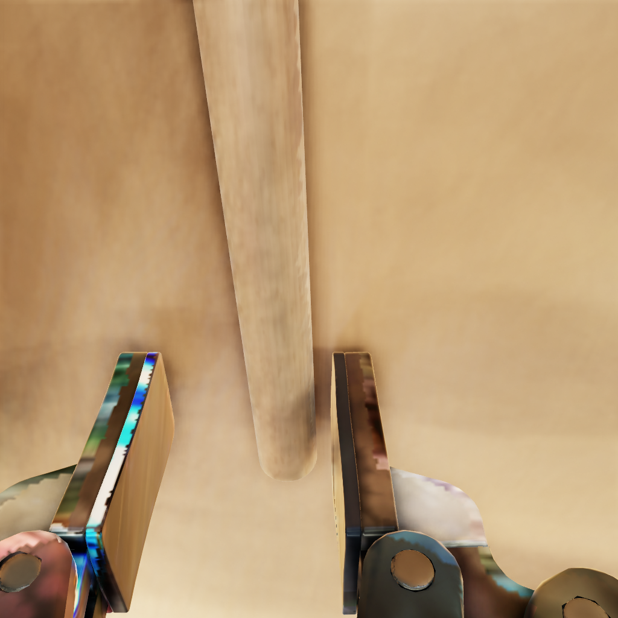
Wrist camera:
**Gripper fingertips — closer to the spot at pixel 0,167 or the spot at pixel 169,461?**
spot at pixel 169,461

**How much lateral travel brings the tool tip in line with the spot at pixel 11,43? Use centimetres.**
left: 3.0

